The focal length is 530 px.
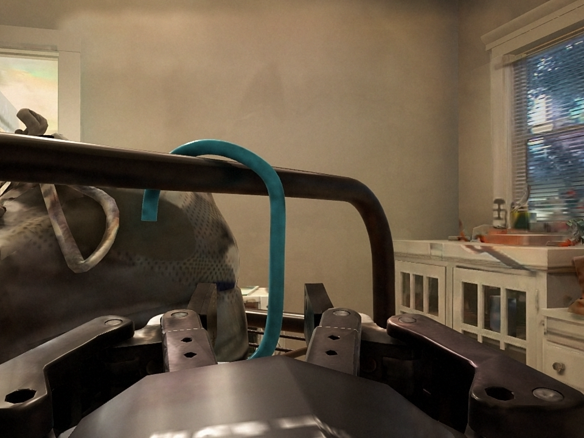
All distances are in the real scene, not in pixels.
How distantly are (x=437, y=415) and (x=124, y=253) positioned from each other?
12.9cm

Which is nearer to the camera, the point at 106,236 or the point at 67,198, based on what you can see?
the point at 106,236

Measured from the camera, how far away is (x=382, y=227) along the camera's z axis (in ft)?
1.078

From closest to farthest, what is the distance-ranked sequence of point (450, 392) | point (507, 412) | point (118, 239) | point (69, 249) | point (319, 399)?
point (319, 399) → point (507, 412) → point (450, 392) → point (69, 249) → point (118, 239)

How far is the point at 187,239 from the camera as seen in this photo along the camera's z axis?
23.3cm

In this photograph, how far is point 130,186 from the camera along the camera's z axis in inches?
7.05

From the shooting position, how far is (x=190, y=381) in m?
0.068

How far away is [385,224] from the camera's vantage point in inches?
12.95

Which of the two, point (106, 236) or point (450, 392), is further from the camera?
point (106, 236)

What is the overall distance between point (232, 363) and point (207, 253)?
0.569ft

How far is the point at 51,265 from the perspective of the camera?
186mm

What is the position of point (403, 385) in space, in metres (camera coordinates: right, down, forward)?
(0.032, 0.048, 0.153)

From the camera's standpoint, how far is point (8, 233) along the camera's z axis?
0.188 m

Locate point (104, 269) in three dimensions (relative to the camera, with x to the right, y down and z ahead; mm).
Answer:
(-72, 20, 200)

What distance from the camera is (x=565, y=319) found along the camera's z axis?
6.007ft

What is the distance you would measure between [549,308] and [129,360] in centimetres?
205.0

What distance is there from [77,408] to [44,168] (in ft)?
0.223

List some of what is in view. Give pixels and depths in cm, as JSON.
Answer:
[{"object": "blue clothes hanger", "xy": [274, 277], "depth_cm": 21.6}]
